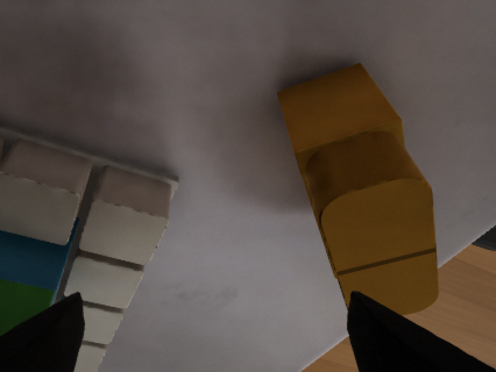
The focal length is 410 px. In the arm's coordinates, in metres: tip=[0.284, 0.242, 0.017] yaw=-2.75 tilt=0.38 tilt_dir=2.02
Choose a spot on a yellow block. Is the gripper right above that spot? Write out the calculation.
Yellow block: pixel (395, 207)
Going straight down, the gripper lands at: (212, 135)
Error right in the picture: about 0.044 m
Error up in the picture: about 0.015 m (as if seen from straight overhead; perspective puts the point's pixel below the landing spot)
Picture right, in the arm's axes = (cos(yaw), sin(yaw)) = (cos(-2.75), sin(-2.75)) = (-0.924, -0.382)
Picture up, in the arm's axes = (-sin(yaw), cos(yaw)) = (0.382, -0.924)
Move = error right * picture right + error up * picture up = 0.044 * (-0.924, -0.382) + 0.015 * (0.382, -0.924) = (-0.035, -0.031) m
New position = tip + move = (0.284, 0.242) + (-0.035, -0.031) = (0.249, 0.211) m
Length of the move = sqrt((-0.035)^2 + (-0.031)^2) = 0.047 m
Lined up (within 0.02 m)? 0.047 >= 0.02, so no
